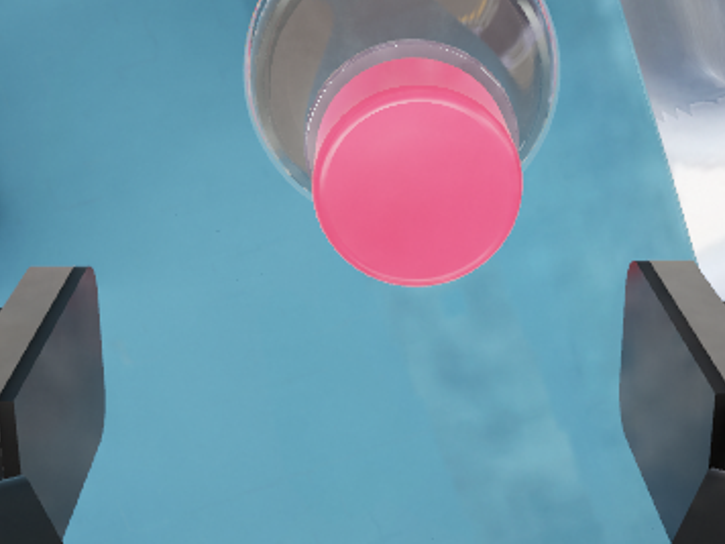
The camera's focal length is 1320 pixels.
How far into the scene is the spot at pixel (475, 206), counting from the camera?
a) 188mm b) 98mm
a)

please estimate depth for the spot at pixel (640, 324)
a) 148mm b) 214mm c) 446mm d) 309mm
a)

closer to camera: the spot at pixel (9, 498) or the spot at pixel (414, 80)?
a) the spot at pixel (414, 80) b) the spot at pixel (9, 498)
b)

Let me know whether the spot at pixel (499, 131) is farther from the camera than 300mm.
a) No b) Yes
a)

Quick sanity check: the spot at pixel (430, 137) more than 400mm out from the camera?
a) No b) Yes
a)

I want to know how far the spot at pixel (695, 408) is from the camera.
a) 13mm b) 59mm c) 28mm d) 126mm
d)

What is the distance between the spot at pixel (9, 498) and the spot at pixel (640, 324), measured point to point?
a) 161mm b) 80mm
b)

